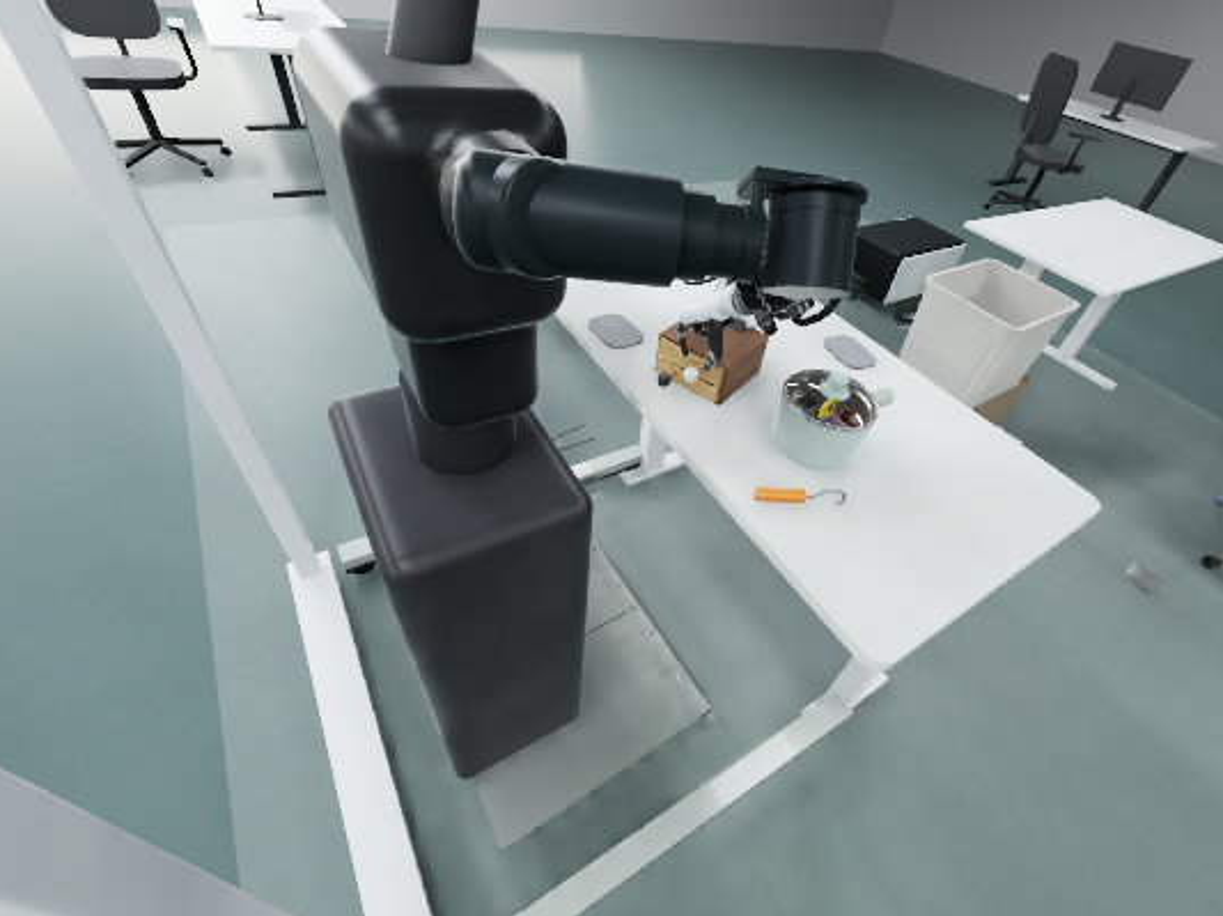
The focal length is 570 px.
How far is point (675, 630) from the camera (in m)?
1.65
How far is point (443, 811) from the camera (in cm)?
125.6
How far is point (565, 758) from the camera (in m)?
1.31
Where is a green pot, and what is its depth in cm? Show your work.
Position in the image: (827, 448)
Edge pixels: (775, 415), (857, 451)
Size in pixels = sqrt((857 - 775)^2 + (451 - 415)^2) = 90 px
Actual size ≈ 14.3 cm
Distance = focal length * actual size / size in pixels = 570 * 14.3 / 90 = 90.6 cm
